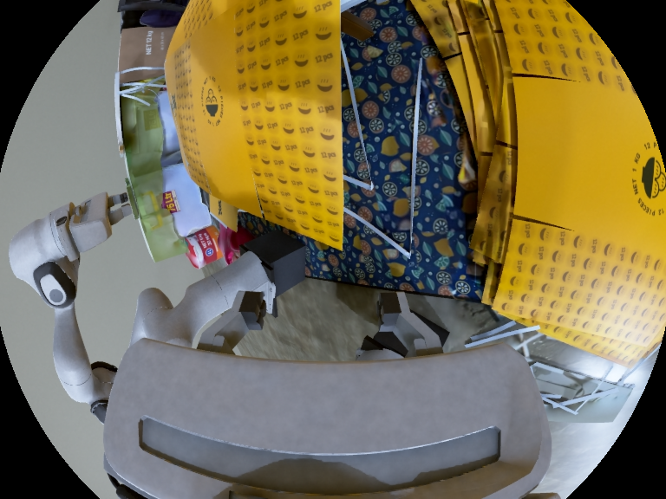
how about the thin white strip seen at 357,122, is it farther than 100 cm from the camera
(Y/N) N
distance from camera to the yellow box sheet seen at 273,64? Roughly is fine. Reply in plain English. Looks like 21 cm.
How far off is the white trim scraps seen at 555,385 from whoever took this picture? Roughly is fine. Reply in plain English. It's roughly 30 cm from the lens.
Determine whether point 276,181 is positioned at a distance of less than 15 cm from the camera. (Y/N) N
